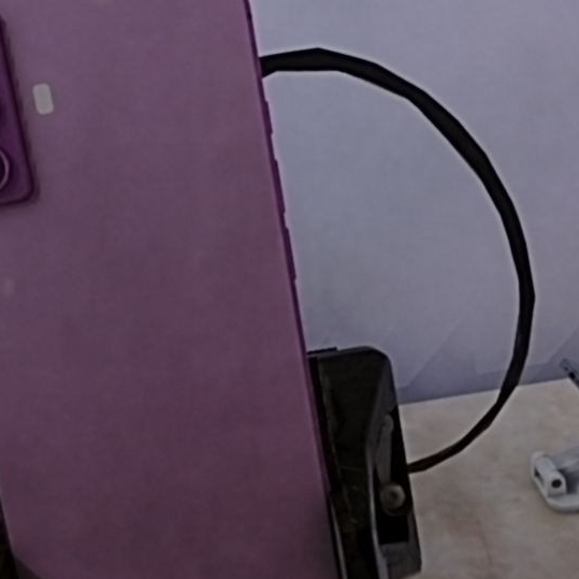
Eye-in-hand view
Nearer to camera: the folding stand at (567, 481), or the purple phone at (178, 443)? the purple phone
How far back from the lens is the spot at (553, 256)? 87.4 centimetres
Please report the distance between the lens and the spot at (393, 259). 86.3 centimetres
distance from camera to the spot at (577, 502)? 65.1 centimetres
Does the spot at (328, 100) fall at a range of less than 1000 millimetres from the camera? yes
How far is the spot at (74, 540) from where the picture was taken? 17.0 centimetres
